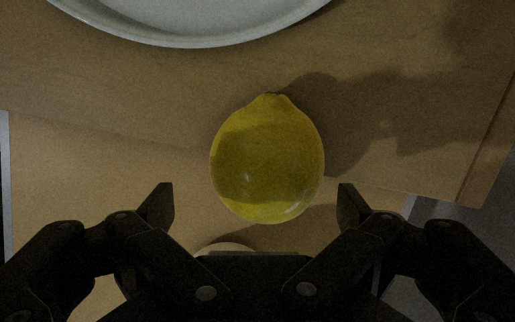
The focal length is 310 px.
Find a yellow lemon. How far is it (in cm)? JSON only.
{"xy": [263, 164], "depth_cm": 15.2}
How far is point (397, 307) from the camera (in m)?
0.461
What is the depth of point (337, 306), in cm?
7.5
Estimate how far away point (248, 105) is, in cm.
17.3
